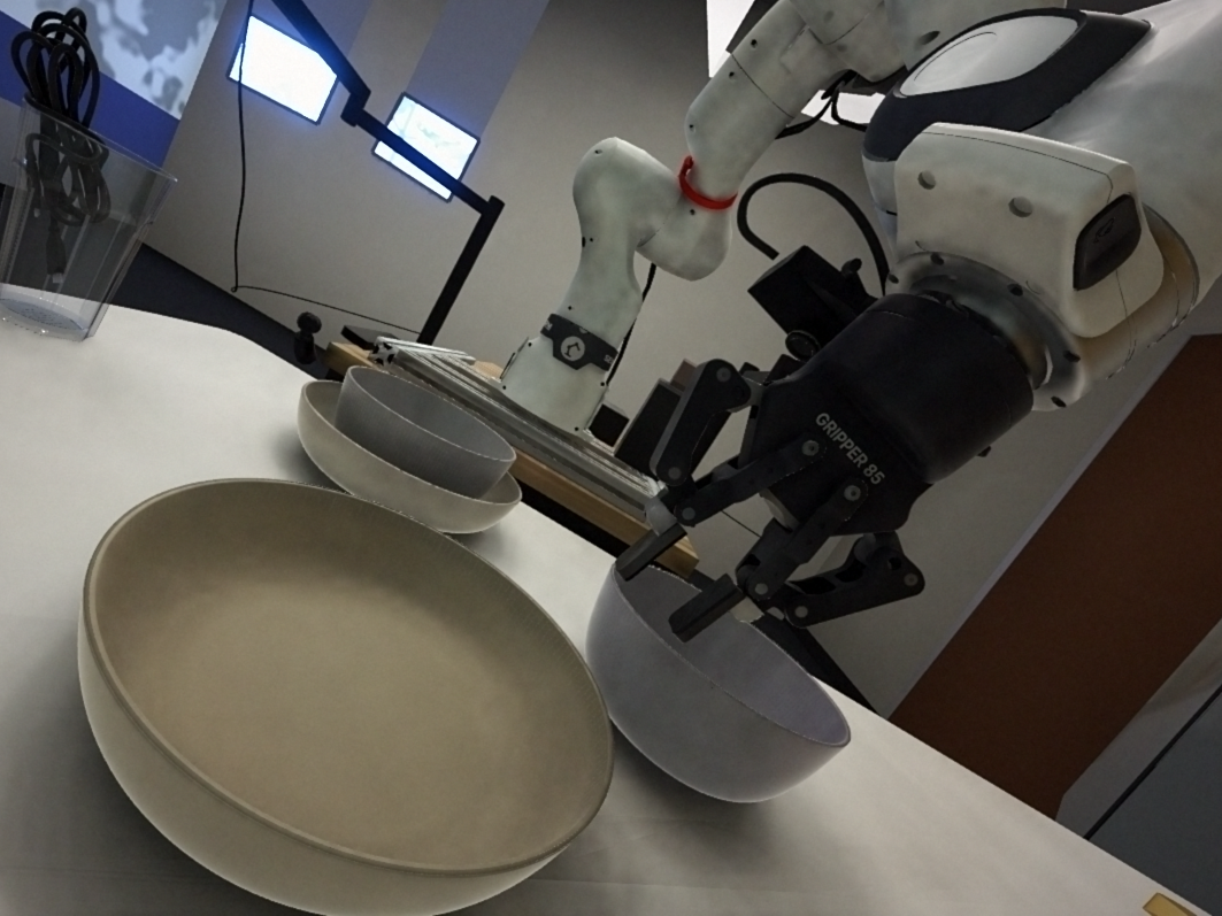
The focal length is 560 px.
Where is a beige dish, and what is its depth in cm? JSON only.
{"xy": [294, 703], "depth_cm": 22.9}
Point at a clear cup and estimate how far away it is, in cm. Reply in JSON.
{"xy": [58, 176], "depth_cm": 37.8}
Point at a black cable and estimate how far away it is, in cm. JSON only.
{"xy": [45, 92], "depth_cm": 37.1}
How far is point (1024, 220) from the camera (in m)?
0.175
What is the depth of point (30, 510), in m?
0.255
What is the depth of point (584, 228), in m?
0.790
